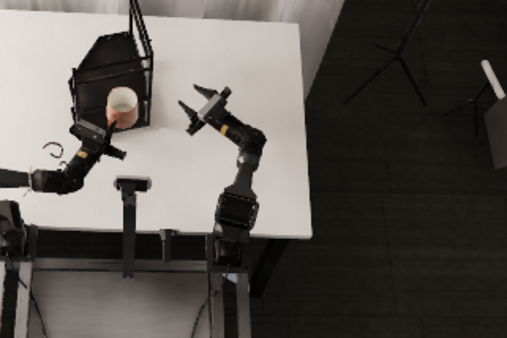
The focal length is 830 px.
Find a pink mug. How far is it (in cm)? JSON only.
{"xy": [123, 114], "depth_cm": 219.0}
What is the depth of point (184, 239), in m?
3.146
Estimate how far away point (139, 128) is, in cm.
250.0
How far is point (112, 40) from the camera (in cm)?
243.8
